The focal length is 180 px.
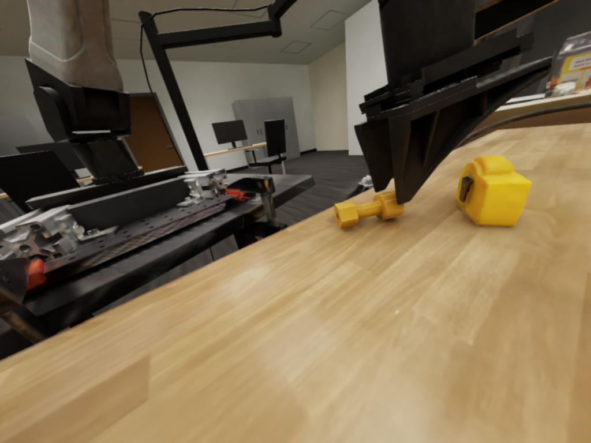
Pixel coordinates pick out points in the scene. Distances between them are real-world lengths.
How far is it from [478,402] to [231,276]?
15.7 centimetres

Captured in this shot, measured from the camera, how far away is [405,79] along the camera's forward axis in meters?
0.123

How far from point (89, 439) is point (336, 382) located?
0.110 metres

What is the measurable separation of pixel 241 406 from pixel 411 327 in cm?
9.2

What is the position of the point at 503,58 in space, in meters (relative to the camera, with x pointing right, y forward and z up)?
(0.149, 0.129, 0.117)

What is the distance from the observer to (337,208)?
0.632 ft

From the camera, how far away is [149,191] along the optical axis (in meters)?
0.286

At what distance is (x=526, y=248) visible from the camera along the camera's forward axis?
134mm

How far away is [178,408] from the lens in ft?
0.271

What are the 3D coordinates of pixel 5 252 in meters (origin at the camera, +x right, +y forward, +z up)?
(-0.457, 0.285, -0.050)

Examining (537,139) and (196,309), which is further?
(537,139)

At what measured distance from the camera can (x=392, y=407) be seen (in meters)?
0.072

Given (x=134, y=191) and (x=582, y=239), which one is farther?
(x=134, y=191)

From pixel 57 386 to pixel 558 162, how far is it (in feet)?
1.913

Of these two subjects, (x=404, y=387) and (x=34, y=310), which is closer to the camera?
(x=404, y=387)

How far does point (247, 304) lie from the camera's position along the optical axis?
0.423 feet

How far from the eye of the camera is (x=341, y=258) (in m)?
0.157

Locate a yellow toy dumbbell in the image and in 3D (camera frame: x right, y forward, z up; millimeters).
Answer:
[390,207], at (98, 186, 14)

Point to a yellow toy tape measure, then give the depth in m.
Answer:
(483, 190), 0.156 m
